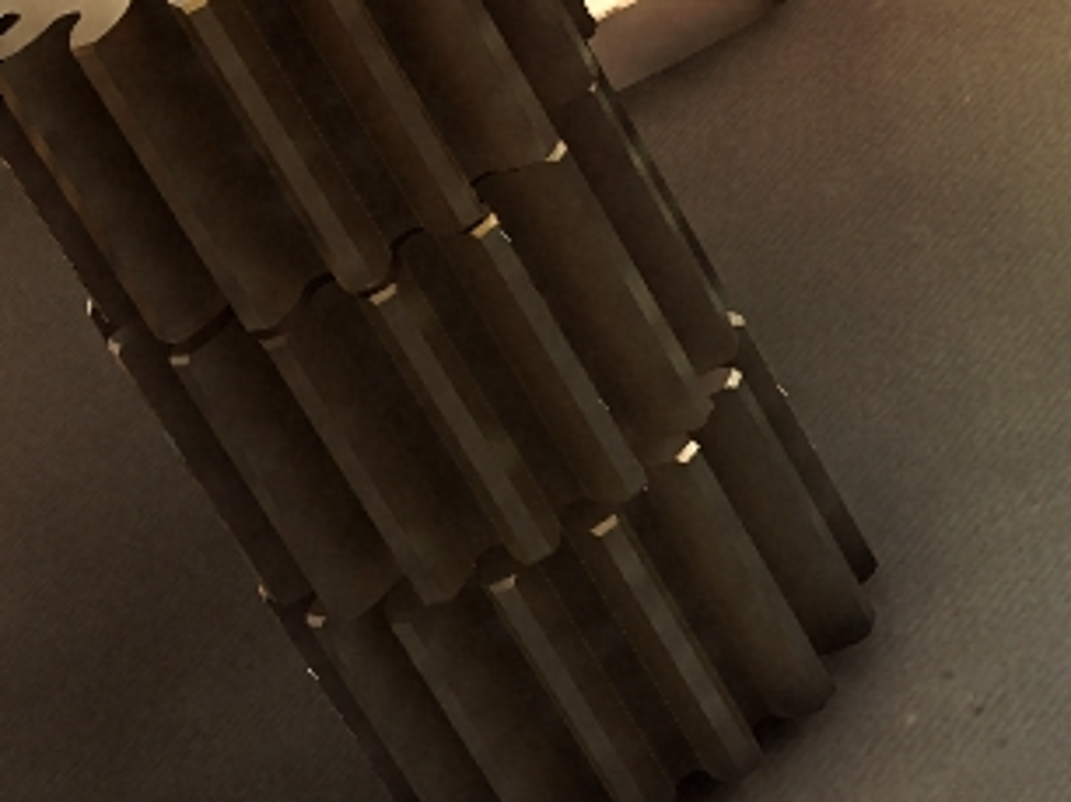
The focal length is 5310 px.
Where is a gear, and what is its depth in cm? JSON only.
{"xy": [470, 393], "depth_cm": 38.4}
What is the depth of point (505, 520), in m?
0.388
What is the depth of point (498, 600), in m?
0.391
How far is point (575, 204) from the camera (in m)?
0.385
